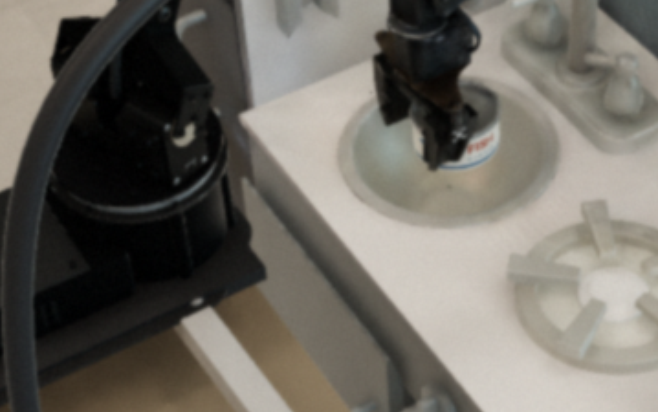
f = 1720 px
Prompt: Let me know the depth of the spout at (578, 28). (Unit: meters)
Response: 1.25m

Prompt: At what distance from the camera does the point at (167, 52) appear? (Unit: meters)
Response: 0.92m

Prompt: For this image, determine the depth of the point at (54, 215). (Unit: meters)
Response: 0.99m

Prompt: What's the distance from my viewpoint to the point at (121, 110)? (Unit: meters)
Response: 0.94m

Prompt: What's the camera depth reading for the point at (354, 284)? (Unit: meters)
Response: 1.23m

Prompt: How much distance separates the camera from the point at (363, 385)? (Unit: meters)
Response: 1.27m

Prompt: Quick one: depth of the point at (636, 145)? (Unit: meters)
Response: 1.24m

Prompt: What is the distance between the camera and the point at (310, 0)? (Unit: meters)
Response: 1.27m

